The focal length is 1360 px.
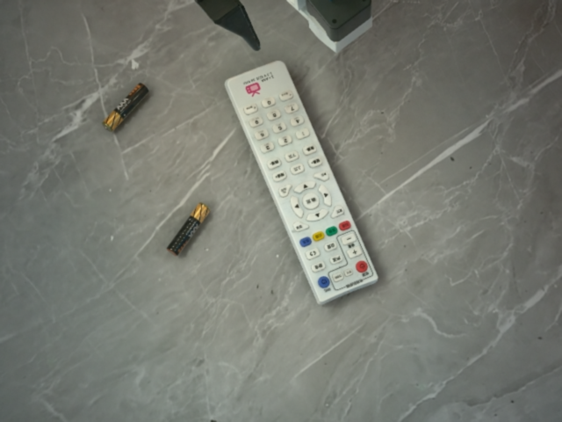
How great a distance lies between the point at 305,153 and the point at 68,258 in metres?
0.190

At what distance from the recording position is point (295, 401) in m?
0.978

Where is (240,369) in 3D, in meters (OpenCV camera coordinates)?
(-0.030, 0.115, 0.981)

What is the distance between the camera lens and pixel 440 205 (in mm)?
1026

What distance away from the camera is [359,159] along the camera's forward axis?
1.030 m

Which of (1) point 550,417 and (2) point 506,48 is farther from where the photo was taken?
(2) point 506,48

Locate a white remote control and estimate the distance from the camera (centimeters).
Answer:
(320, 243), 99.3 centimeters

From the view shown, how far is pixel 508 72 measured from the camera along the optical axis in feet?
3.472

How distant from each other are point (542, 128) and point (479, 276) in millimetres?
129

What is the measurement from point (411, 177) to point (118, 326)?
0.811 feet

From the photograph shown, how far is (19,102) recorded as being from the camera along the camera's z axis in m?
1.020

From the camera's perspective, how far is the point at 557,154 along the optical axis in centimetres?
104.4

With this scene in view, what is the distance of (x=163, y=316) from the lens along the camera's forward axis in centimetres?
98.7

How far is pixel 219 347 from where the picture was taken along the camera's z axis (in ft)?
3.229

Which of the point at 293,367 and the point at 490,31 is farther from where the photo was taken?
the point at 490,31

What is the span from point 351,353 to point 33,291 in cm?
23.6

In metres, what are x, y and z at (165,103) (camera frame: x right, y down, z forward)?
(-0.088, -0.082, 1.029)
